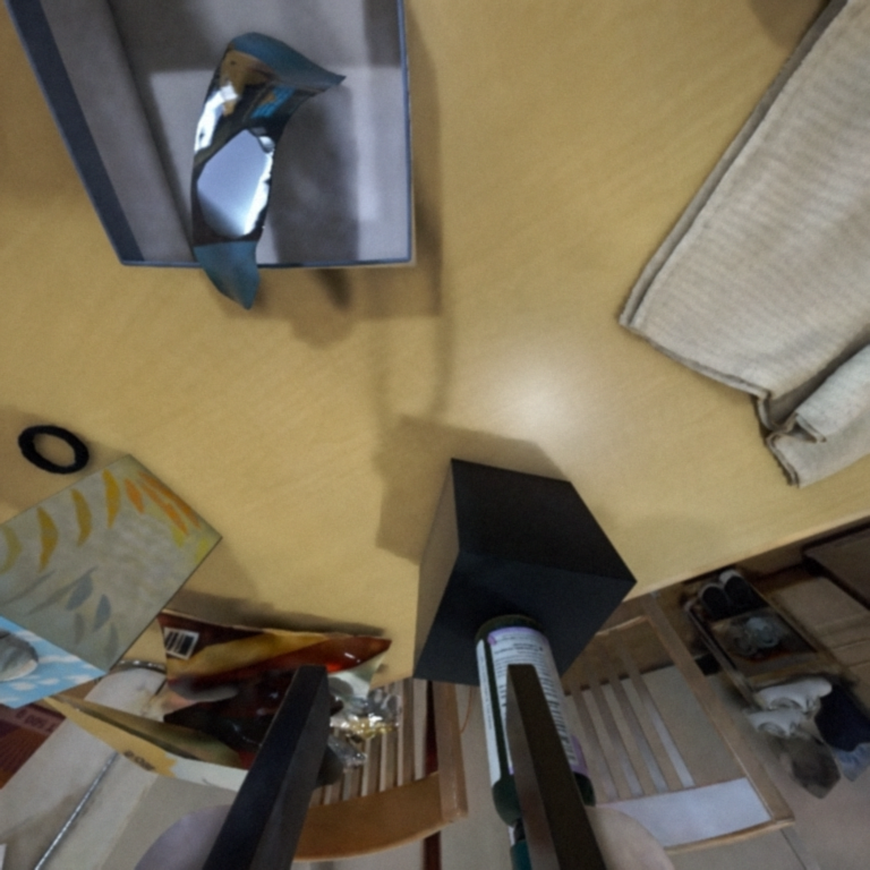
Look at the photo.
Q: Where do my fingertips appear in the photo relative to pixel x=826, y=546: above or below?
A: Below
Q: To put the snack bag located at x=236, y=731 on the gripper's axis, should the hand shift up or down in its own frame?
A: down
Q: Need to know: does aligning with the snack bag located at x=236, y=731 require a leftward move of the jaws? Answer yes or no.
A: Yes
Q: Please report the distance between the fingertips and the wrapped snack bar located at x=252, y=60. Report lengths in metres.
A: 0.272
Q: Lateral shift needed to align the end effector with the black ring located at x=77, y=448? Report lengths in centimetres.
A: 31.4 to the left
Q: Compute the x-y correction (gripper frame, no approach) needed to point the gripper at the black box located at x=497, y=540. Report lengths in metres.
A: 0.046 to the right; 0.013 down
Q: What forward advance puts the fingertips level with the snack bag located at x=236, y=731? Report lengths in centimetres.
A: 20.8
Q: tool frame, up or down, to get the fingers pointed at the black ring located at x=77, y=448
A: up
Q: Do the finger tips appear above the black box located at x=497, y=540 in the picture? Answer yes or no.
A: No
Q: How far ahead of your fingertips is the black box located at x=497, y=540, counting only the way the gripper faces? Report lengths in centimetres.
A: 11.2
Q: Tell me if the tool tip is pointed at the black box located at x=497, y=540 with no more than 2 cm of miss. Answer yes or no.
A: No
